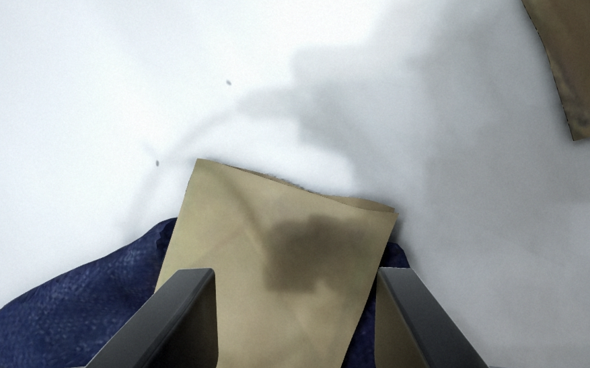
Of the two, the surface at column 301, row 174 and the surface at column 38, row 187, which one is farther back?
Answer: the surface at column 38, row 187
between the surface at column 123, row 320 and the surface at column 453, row 178 which is further from camera
Answer: the surface at column 123, row 320
In terms of distance from the camera, does the surface at column 466, row 170 exceed the surface at column 112, row 230? (yes/no)
Answer: no
How much is the distance from the surface at column 123, row 320 to the surface at column 463, row 0 (centimetres)? No need to be exact. Write numbers in words.
Answer: twenty-four centimetres
How far off is the surface at column 463, row 0 from whoever took this picture (centimetres)? No need to be exact. Write numbers in words.
Answer: fourteen centimetres
Taking depth into account, what's the distance between the surface at column 301, row 174 and the surface at column 112, row 230 (centimetres)? No need to be exact. Write numbers in words.
Answer: twelve centimetres
